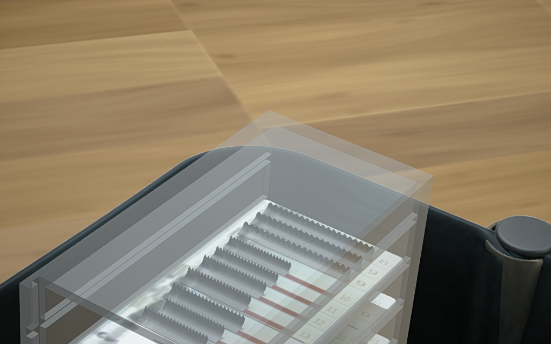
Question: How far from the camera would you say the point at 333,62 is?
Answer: About 208 centimeters.

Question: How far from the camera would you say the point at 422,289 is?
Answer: About 47 centimeters.

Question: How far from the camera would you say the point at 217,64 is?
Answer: About 205 centimeters.

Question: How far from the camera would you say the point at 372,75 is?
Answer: About 206 centimeters.

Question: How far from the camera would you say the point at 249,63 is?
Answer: About 206 centimeters.

